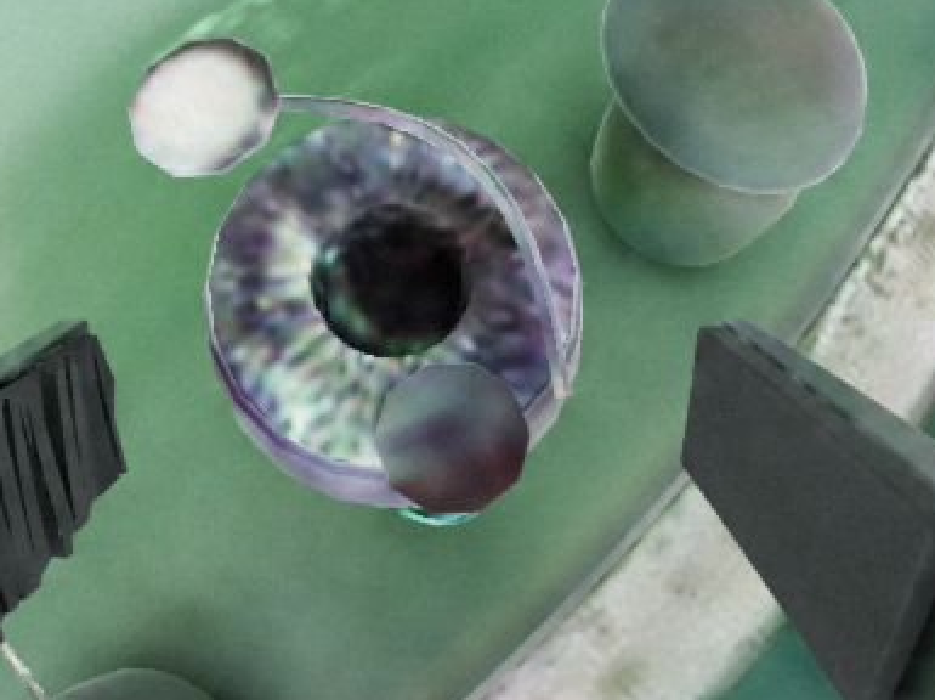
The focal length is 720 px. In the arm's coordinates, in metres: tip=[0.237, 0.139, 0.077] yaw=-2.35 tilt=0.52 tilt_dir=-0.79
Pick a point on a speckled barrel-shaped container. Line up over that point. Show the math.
Speckled barrel-shaped container: at (343, 256)
Where the gripper would land: (403, 429)
Gap right in the image ~ -0.007 m
Gap up in the image ~ 0.018 m
Image right, in the arm's axes = (cos(yaw), sin(yaw)) = (cos(-2.35), sin(-2.35)) = (-0.703, -0.711)
Image up, in the arm's axes = (-sin(yaw), cos(yaw)) = (0.711, -0.703)
Move = gap right * image right + gap up * image up = -0.007 * (-0.703, -0.711) + 0.018 * (0.711, -0.703) = (0.018, -0.008) m
Target = tip + move = (0.237, 0.139) + (0.018, -0.008) = (0.255, 0.131) m
Distance to move = sqrt(0.018**2 + (-0.008)**2) = 0.01970 m
Already lined up (within 0.02 m)? 0.01970 < 0.02, so yes
